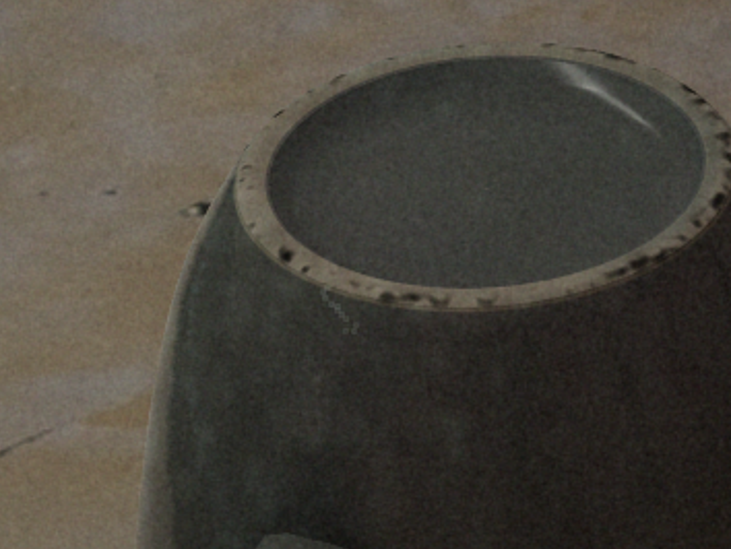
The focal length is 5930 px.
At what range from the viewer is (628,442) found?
0.557 m

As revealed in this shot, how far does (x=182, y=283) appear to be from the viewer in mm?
581

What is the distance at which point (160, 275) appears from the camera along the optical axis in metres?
0.756

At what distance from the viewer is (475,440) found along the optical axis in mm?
555

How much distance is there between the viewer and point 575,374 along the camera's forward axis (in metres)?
0.555

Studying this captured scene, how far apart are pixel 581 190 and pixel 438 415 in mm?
32

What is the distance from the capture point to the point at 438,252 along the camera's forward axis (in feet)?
1.860

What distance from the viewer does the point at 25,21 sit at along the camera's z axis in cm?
81.3

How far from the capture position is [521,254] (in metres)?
0.566

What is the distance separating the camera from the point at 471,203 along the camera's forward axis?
574 millimetres

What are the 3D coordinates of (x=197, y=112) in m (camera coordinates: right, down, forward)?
(-0.022, -0.022, 0.790)

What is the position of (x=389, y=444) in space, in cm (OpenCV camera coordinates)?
(0.2, 1.6, 55.7)

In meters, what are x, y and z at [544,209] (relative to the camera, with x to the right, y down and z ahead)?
(0.017, -0.006, 0.572)
